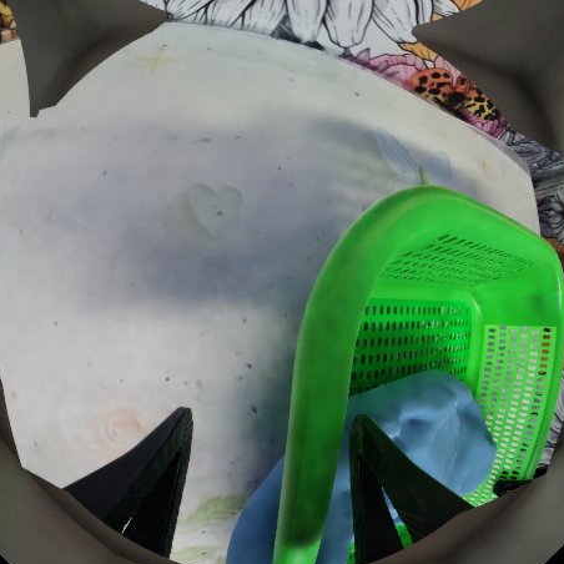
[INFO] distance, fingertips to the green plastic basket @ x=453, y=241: 12 centimetres
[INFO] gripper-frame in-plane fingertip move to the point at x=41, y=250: left by 15 centimetres and up by 5 centimetres
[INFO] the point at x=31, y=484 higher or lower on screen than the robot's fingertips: lower
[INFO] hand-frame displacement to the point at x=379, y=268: right by 3 centimetres, up by 6 centimetres and forward by 1 centimetre
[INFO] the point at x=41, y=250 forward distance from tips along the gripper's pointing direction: 6 centimetres
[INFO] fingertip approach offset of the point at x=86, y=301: 5 centimetres
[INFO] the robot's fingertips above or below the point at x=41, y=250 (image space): below
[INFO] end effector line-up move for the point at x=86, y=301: left by 11 centimetres and up by 2 centimetres
